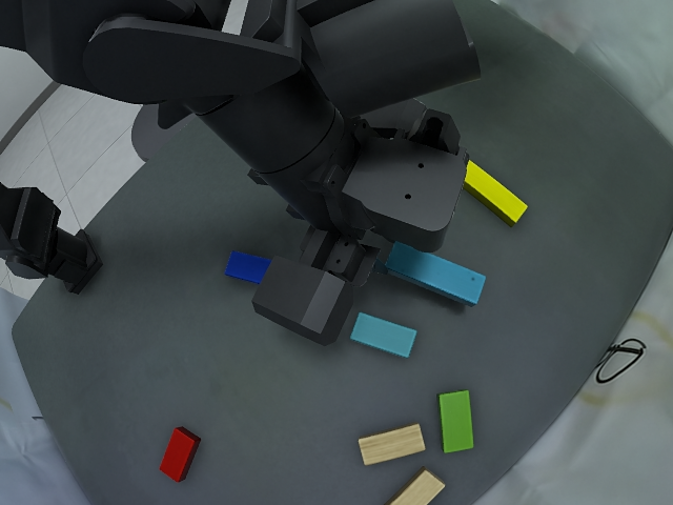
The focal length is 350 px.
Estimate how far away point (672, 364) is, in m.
0.188
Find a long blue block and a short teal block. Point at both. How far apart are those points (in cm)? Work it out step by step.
Long blue block: pixel (410, 270), depth ≈ 28.4 cm
Short teal block: pixel (388, 332), depth ≈ 30.3 cm
Offset across the image ≈ 5.8 cm
Depth offset = 30.3 - 28.4 = 1.9 cm
Distance = √(offset across the image² + depth offset²) = √(5.8² + 1.9²) = 6.1 cm
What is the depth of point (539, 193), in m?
0.345
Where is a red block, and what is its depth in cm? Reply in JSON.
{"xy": [172, 468], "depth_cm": 27.9}
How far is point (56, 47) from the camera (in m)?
0.078
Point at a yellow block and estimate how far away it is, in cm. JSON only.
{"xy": [497, 199], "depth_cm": 33.2}
